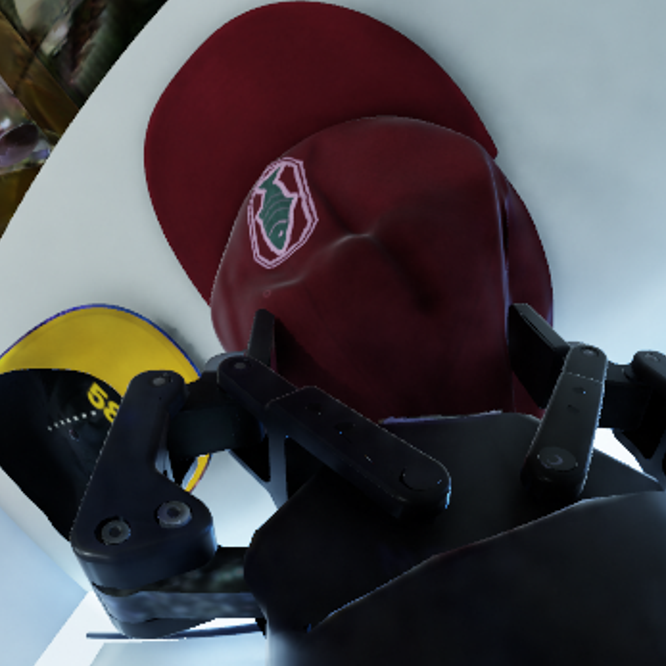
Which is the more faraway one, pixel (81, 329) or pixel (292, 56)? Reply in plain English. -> Pixel (81, 329), I'd say.
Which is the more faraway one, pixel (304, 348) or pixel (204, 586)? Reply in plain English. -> Pixel (304, 348), I'd say.
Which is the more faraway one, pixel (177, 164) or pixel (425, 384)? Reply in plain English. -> Pixel (177, 164), I'd say.
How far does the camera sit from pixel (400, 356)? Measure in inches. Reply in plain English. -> 5.2 inches, roughly.
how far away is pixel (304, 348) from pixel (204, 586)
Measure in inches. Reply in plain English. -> 3.4 inches or so.
